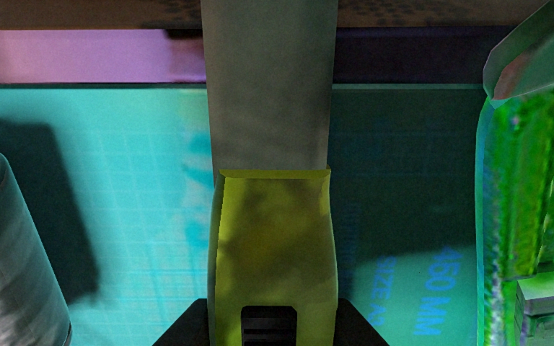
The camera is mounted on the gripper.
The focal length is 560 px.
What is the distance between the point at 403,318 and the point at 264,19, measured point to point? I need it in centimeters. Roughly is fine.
Just about 10 centimeters.
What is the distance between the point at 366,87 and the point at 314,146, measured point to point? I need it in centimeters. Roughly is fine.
Just about 2 centimeters.
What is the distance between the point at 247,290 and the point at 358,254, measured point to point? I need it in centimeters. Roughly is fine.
Just about 4 centimeters.
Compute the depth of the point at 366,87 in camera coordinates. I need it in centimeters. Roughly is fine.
Somewhere near 10 centimeters.
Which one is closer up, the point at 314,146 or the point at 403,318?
Pretty sure it's the point at 314,146.
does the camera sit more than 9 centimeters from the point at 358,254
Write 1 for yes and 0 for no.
1
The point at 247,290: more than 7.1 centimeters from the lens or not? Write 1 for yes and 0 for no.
1
